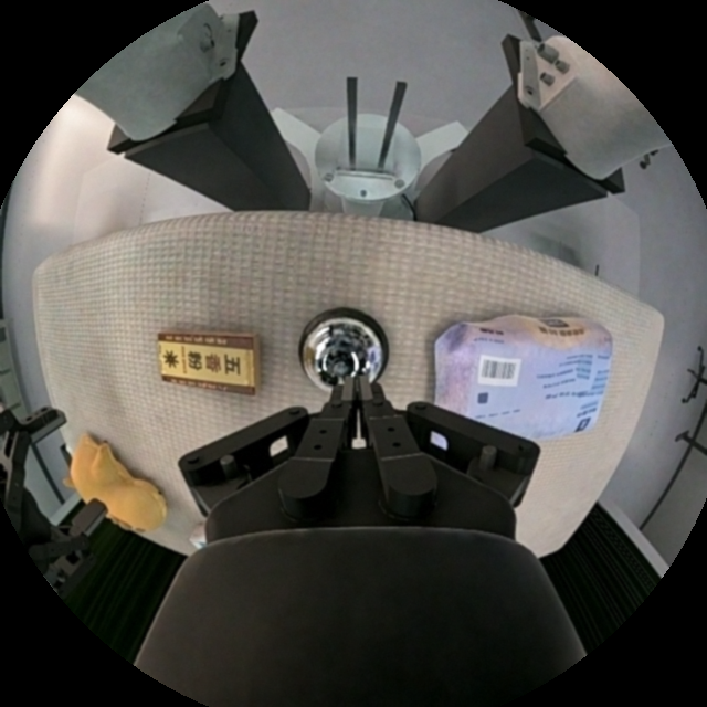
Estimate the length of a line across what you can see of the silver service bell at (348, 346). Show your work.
Physical size ≈ 8.0 cm
Opposite edges: (299, 358), (386, 337)
Apparent size = √((386 - 299)² + (358 - 337)²) = 89 px
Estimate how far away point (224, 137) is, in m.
0.22
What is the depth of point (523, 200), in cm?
31.7
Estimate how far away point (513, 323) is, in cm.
19.9
